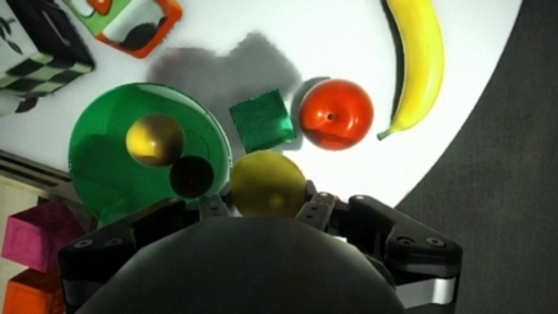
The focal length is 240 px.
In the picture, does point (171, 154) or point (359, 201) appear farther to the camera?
point (171, 154)

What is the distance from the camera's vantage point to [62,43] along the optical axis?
24.8 cm

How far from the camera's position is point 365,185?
0.31 m

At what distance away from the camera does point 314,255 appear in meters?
0.04

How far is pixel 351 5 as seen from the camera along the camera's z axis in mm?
272

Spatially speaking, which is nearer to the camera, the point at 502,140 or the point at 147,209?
the point at 147,209

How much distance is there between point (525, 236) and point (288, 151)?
141.0cm

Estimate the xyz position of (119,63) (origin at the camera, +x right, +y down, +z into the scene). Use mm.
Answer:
(-192, -112, 289)

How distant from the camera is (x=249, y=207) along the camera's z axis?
0.15m

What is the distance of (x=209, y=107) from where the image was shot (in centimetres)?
29.5

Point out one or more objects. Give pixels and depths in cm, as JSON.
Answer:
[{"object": "banana", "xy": [421, 31], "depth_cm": 23.9}, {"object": "green block", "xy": [253, 117], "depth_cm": 24.5}, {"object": "yellow fruit", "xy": [162, 141], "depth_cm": 24.6}, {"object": "dark round fruit", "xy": [195, 174], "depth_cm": 25.9}]

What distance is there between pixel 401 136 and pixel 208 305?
1.032 ft

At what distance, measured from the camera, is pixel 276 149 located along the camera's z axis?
302mm

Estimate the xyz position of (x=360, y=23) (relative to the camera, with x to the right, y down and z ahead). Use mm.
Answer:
(93, -153, 275)

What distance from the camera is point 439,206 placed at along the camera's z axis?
3.532 ft

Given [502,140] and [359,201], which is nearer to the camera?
[359,201]

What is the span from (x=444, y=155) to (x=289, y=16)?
104.4cm

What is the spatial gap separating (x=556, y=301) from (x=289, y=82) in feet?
5.74
